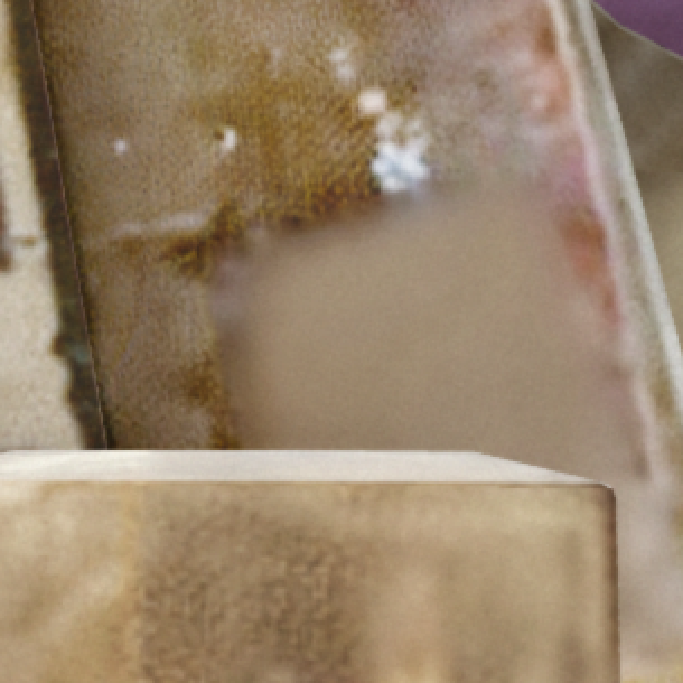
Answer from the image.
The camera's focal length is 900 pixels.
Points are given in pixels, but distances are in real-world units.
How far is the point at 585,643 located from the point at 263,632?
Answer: approx 3.5 centimetres
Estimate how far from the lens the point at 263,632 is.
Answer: 9.7 centimetres or so.
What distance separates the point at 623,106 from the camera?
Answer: Looks like 83.5 centimetres.
